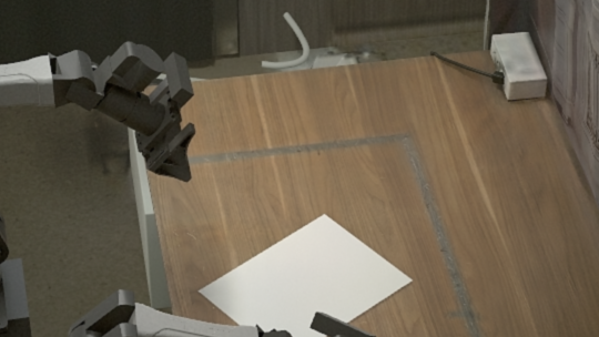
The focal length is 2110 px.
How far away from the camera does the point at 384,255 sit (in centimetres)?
352.1

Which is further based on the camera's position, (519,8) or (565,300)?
(519,8)

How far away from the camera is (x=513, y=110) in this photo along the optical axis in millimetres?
3802

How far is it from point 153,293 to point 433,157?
110.1 centimetres

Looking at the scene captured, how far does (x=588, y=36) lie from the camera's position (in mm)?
3486

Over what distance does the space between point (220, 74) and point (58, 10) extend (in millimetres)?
450

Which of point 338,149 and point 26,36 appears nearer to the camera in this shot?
point 338,149

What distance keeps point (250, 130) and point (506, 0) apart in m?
0.598

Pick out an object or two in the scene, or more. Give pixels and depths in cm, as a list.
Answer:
- white power strip [520, 70]: 381.1 cm

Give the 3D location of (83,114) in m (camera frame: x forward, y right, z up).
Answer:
(5.149, -0.525, 0.131)

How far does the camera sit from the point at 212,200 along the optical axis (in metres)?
3.625

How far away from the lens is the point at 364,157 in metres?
3.706

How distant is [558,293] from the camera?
3453 millimetres

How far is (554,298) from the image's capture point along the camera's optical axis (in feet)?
11.297

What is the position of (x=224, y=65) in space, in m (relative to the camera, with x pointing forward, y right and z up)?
(5.289, -0.187, 0.257)

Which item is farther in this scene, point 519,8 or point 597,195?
point 519,8

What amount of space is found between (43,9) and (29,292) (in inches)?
29.42

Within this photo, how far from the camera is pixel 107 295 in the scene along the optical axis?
4681 millimetres
